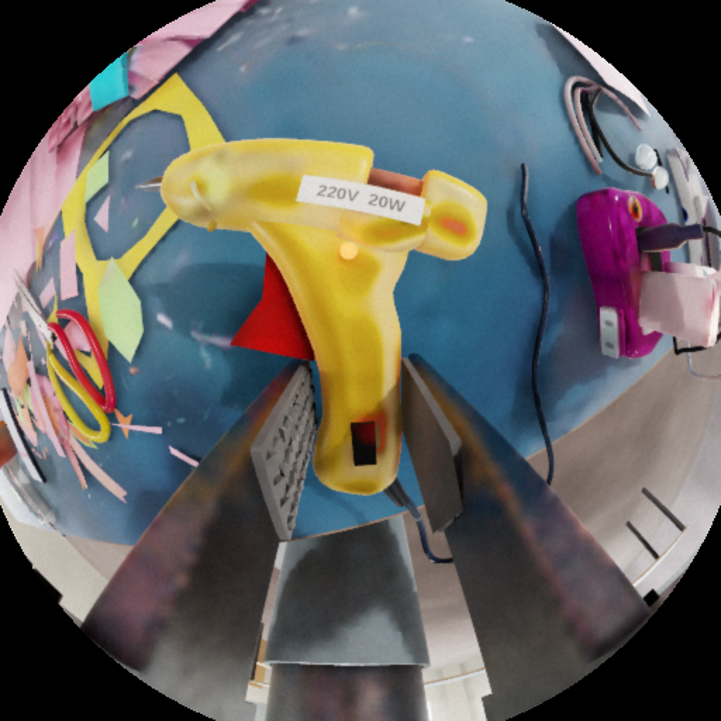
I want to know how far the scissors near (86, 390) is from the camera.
~12.0 cm
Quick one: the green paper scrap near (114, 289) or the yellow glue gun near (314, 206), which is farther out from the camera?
the green paper scrap
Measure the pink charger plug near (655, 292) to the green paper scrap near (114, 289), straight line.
~30.5 cm
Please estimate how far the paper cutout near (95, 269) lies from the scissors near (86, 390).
~8.6 cm
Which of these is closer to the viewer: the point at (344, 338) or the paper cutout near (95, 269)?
the point at (344, 338)
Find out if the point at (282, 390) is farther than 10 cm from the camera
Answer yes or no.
no
